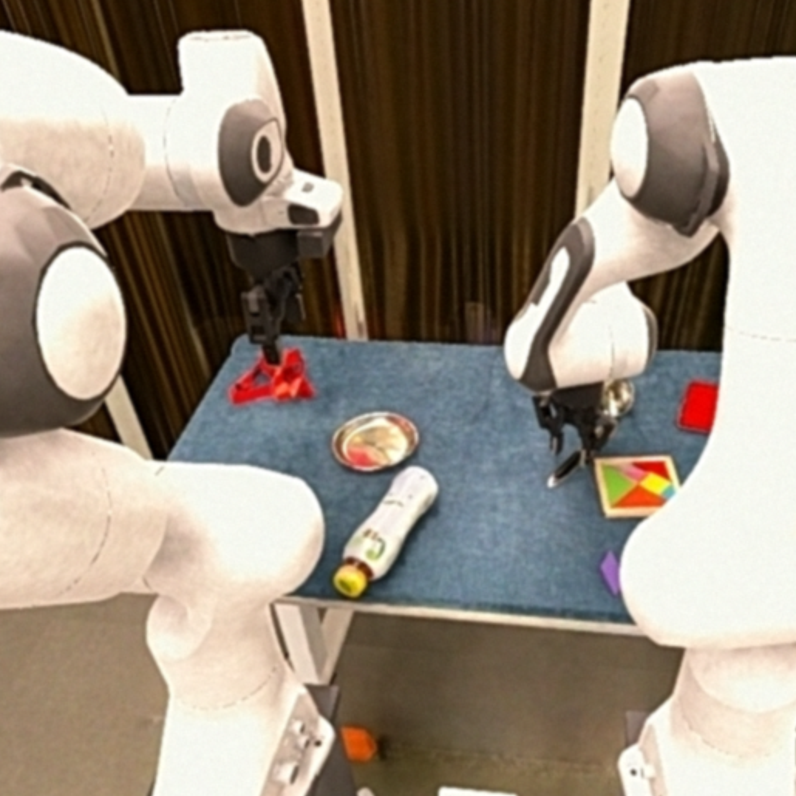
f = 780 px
Could a parallel gripper set to 0.3 ft close around the white bottle located at (410, 501)? Return a boolean. Answer: True
What's the actual width across the silver metal plate located at (377, 449)? Answer: About 0.4 ft, judging by the image.
